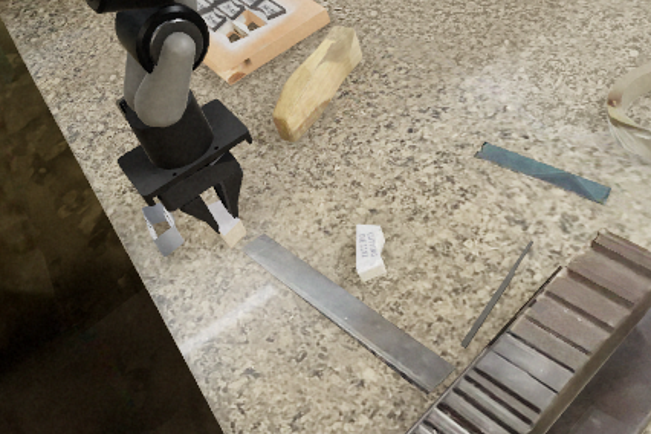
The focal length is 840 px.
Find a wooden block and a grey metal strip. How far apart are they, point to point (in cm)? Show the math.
Wooden block: pixel (315, 78), depth ≈ 83.9 cm
Grey metal strip: pixel (266, 252), depth ≈ 74.9 cm
Offset in the image plane ≈ 17.4 cm
Depth offset = 83.9 - 74.9 = 9.0 cm
Straight-line distance = √(offset in the image plane² + depth offset²) = √(17.4² + 9.0²) = 19.6 cm
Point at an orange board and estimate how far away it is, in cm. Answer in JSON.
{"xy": [280, 11], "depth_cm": 97.2}
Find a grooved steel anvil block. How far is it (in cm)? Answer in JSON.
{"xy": [593, 310], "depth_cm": 55.0}
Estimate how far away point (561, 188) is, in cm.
71.6
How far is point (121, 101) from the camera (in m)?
0.737
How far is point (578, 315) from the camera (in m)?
0.551
